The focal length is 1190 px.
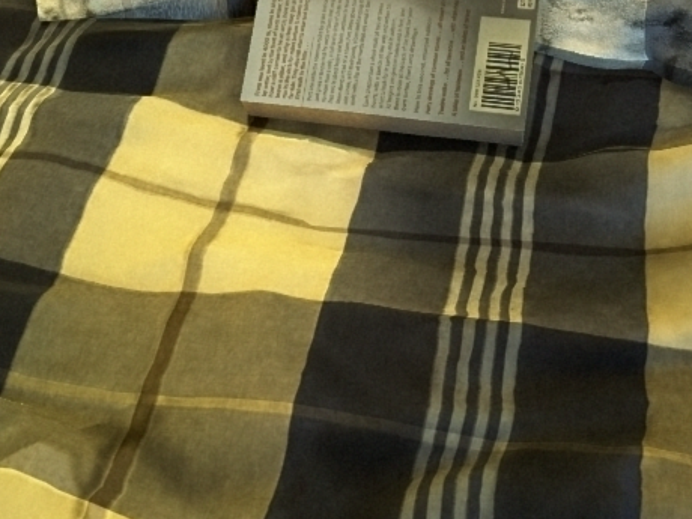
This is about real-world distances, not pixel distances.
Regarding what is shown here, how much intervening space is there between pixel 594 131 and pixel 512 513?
27.5 centimetres

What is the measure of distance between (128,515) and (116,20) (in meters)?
0.376

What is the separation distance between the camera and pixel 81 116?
707mm

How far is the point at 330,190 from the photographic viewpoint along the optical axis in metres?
0.697

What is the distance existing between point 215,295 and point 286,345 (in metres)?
0.058

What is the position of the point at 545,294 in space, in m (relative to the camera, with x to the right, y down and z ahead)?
(0.102, 0.017, 0.622)

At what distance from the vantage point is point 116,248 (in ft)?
2.122

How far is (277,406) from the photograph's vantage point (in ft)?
1.822

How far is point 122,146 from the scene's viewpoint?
2.288 ft

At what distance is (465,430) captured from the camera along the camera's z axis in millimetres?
555

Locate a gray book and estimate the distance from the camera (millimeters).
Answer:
(449, 68), 709 millimeters

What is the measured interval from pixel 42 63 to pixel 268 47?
147 mm

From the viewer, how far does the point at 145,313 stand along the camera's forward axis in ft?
2.015

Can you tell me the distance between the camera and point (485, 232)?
667 mm

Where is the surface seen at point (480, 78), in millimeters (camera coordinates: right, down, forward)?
(79, -107, 705)
